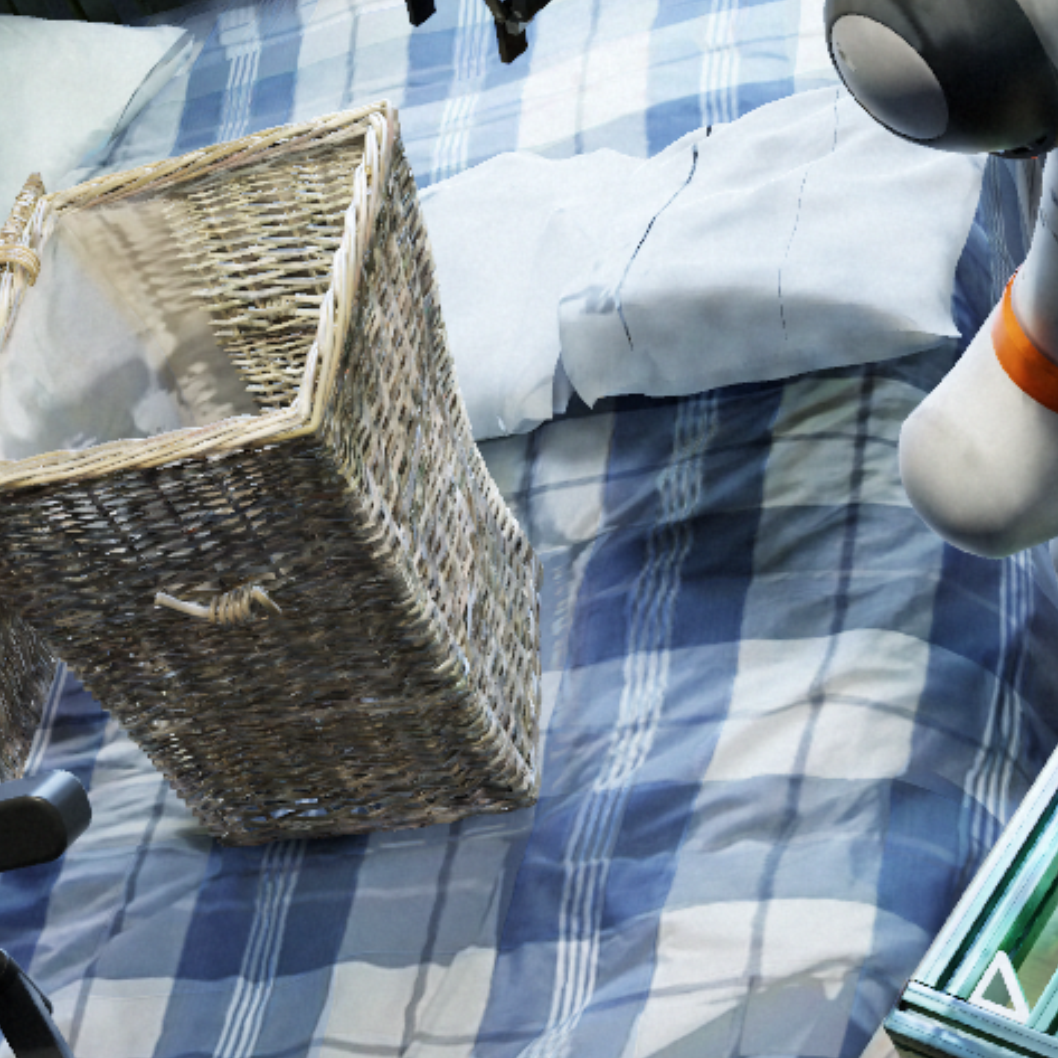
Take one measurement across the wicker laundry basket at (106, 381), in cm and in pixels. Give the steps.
Actual span ≈ 57.2 cm
Edge pixels: (138, 167), (278, 840)
Apparent span = sqrt((278 - 138)^2 + (840 - 167)^2) = 687 px
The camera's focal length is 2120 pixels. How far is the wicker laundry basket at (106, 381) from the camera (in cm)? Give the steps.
Depth = focal length * actual span / apparent span = 2120 * 57.2 / 687 = 176.5 cm
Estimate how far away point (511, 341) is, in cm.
198.5
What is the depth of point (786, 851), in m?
1.57
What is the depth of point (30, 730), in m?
1.77
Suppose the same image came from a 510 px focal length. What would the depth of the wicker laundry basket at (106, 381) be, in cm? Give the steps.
Depth = focal length * actual span / apparent span = 510 * 57.2 / 687 = 42.5 cm
